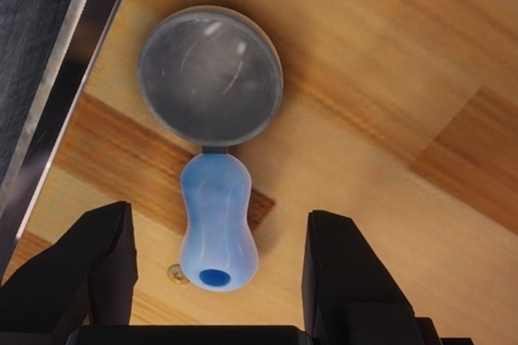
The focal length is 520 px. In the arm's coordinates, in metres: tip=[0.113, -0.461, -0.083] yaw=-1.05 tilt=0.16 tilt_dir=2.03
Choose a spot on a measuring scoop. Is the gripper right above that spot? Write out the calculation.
Measuring scoop: at (207, 49)
Going straight down, the gripper lands at: (222, 221)
Offset right in the image ≈ -0.006 m
Offset up in the image ≈ 0.042 m
Image right, in the arm's axes = (cos(yaw), sin(yaw)) = (cos(-1.05), sin(-1.05)) = (0.498, -0.867)
Image up, in the arm's axes = (-sin(yaw), cos(yaw)) = (0.867, 0.498)
Move = offset right * image right + offset up * image up = -0.006 * (0.498, -0.867) + 0.042 * (0.867, 0.498) = (0.033, 0.026) m
Goal = tip + move = (0.113, -0.461) + (0.033, 0.026) = (0.146, -0.435) m
Length of the move = sqrt(0.033^2 + 0.026^2) = 0.042 m
Lined up (within 0.02 m)? 0.042 >= 0.02, so no
